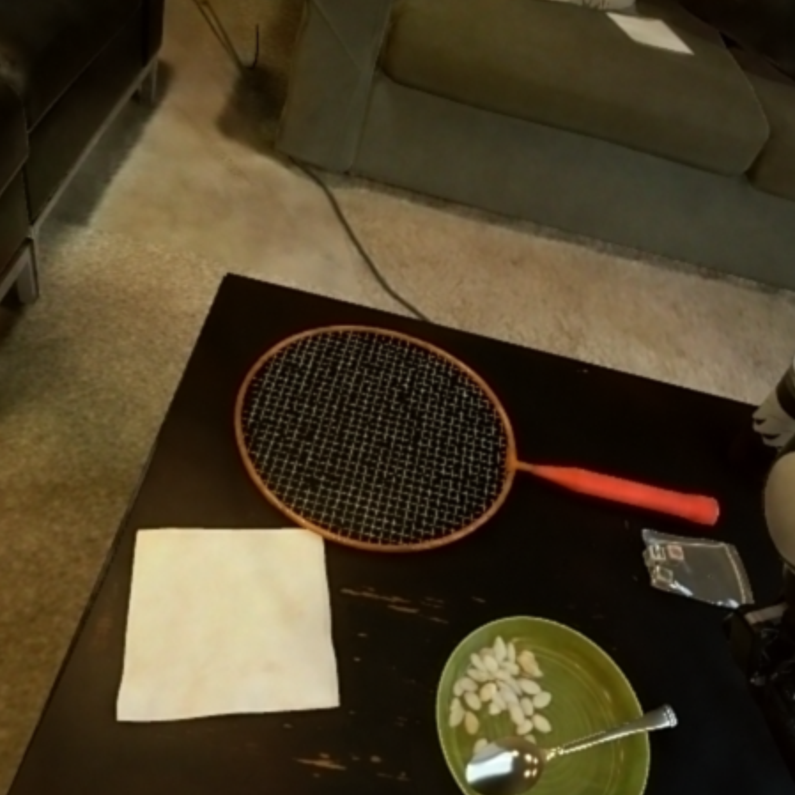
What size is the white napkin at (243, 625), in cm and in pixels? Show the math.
Real span ≈ 16.4 cm
Edge pixels: (127, 625), (330, 625)
Span in pixels = 330 - 127 = 203 px
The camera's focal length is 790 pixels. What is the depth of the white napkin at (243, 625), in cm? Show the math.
Depth = focal length · real span / span in pixels = 790 · 16.4 / 203 = 63.8 cm
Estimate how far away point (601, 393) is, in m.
0.971
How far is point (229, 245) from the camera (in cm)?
157.4
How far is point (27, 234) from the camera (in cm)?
130.4
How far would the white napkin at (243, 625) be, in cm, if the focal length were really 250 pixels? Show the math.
Depth = focal length · real span / span in pixels = 250 · 16.4 / 203 = 20.2 cm
